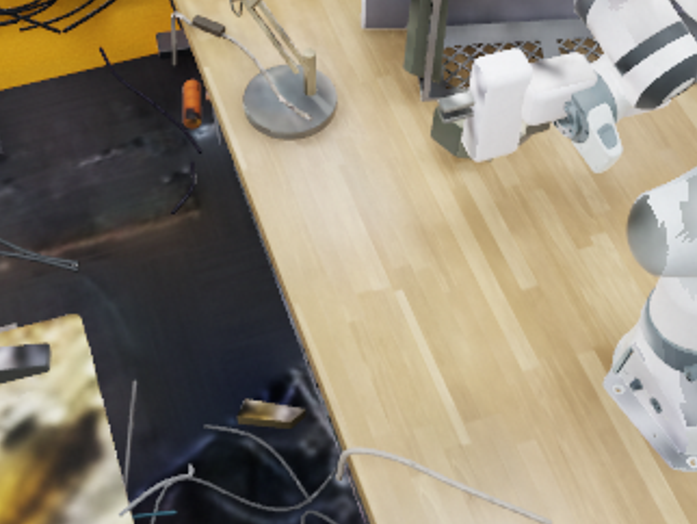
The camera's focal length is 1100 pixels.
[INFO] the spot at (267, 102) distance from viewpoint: 1.77 m
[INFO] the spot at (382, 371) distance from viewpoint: 1.51 m
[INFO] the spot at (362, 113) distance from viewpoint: 1.78 m
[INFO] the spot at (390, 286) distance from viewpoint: 1.59 m
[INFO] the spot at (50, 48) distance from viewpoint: 2.88 m
